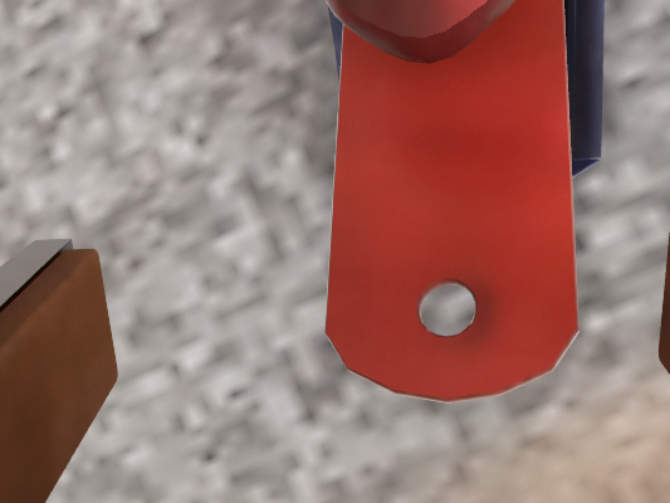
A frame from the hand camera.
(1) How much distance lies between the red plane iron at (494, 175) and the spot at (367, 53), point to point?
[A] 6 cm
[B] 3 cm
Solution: B
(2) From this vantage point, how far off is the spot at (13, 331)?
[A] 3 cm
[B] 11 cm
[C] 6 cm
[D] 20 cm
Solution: C
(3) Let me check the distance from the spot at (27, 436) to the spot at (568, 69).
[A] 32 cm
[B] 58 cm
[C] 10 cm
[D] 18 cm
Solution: C
